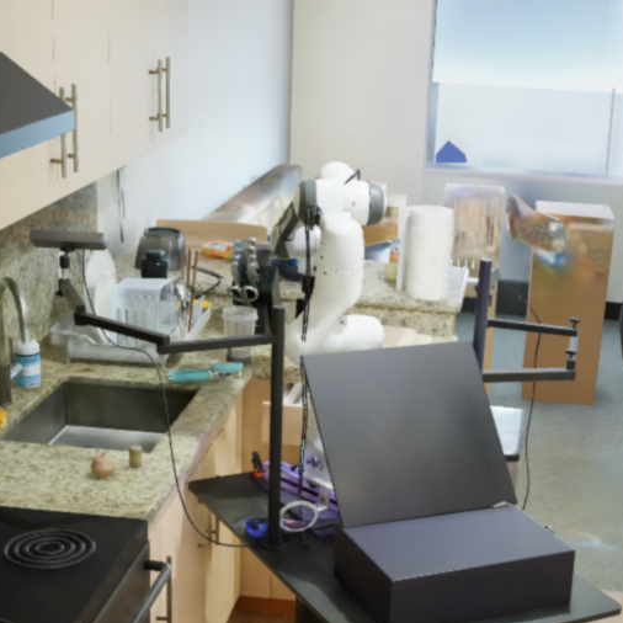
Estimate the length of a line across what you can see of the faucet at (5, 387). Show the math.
Real size ≈ 11.1 cm
Opposite edges: (5, 364), (5, 405)
Size in the image = 405 - 364 = 41 px
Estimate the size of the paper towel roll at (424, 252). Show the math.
Real size ≈ 29.8 cm
Opposite edges: (421, 300), (428, 205)
Size in the image = √((428 - 421)² + (300 - 205)²) = 95 px
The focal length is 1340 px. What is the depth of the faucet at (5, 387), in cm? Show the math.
Distance = focal length × real size / size in the image = 1340 × 11.1 / 41 = 362.8 cm
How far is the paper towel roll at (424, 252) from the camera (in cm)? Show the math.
Distance = focal length × real size / size in the image = 1340 × 29.8 / 95 = 420.3 cm
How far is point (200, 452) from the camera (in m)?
3.44
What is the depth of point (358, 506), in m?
2.84
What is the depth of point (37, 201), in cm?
292.7
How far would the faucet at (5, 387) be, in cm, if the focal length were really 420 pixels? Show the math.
Distance = focal length × real size / size in the image = 420 × 11.1 / 41 = 113.7 cm
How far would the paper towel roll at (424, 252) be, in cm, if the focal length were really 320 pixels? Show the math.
Distance = focal length × real size / size in the image = 320 × 29.8 / 95 = 100.4 cm
